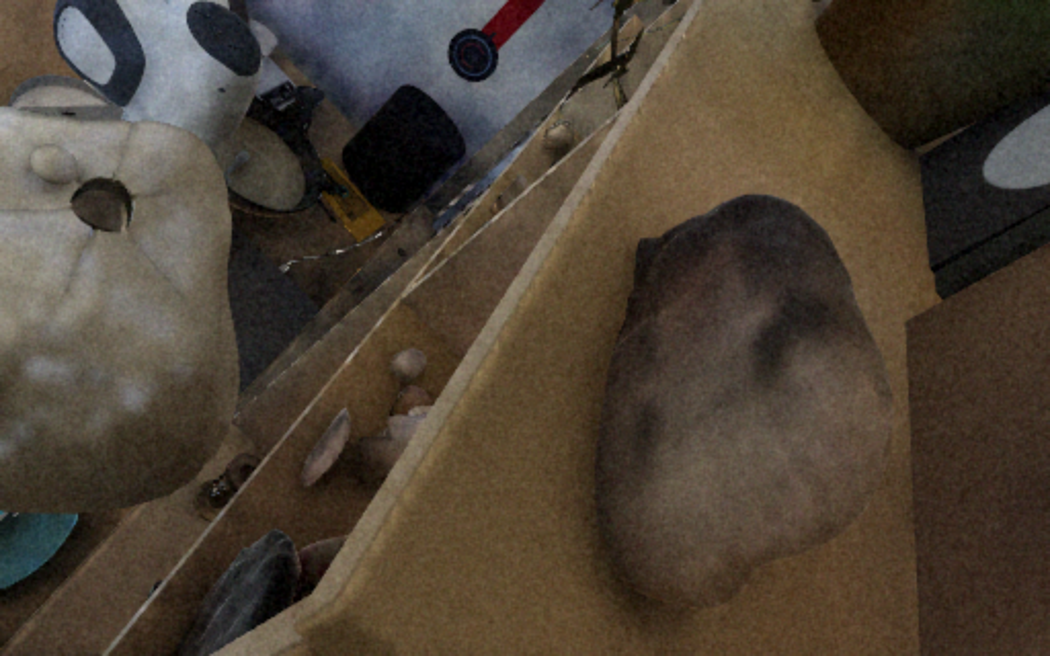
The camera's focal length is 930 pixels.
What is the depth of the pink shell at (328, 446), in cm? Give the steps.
Actual size ≈ 4.3 cm
Opposite edges: (303, 482), (350, 418)
Size in the image = √((350 - 303)² + (482 - 418)²) = 79 px
Distance from the camera = focal length × actual size / size in the image = 930 × 4.3 / 79 = 50.6 cm
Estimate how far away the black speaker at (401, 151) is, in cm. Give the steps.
Actual size ≈ 18.0 cm
Opposite edges: (361, 192), (442, 110)
Size in the image = √((442 - 361)² + (192 - 110)²) = 115 px
Distance from the camera = focal length × actual size / size in the image = 930 × 18.0 / 115 = 145.6 cm
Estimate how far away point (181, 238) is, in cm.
38.3
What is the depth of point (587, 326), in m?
0.269
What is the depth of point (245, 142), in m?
1.322
